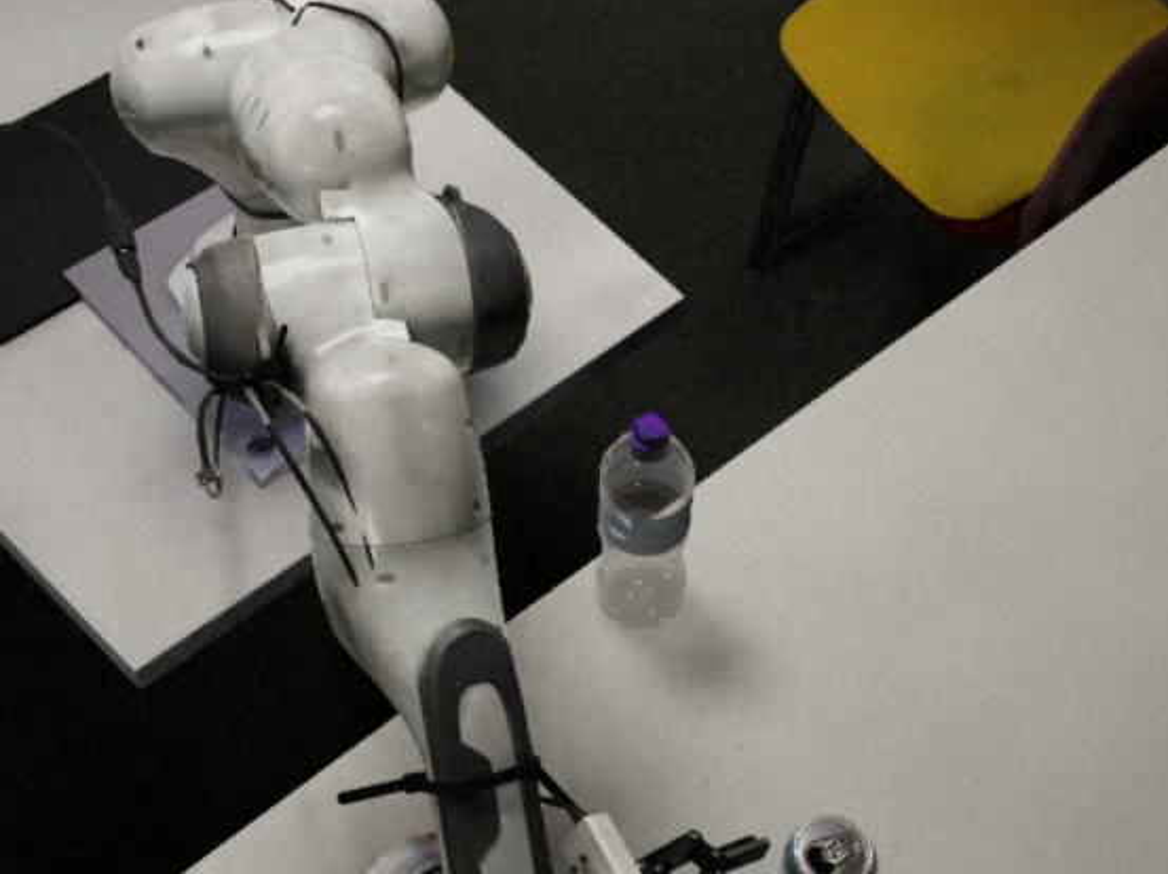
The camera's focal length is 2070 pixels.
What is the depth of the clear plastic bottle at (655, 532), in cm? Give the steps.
True size ≈ 6.9 cm
Edges: (600, 530), (688, 534)
Apparent size = √((688 - 600)² + (534 - 530)²) = 88 px
Depth = focal length · true size / apparent size = 2070 · 6.9 / 88 = 162.3 cm
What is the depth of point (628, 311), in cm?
189.6
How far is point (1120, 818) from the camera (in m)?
1.623
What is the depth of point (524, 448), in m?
2.711
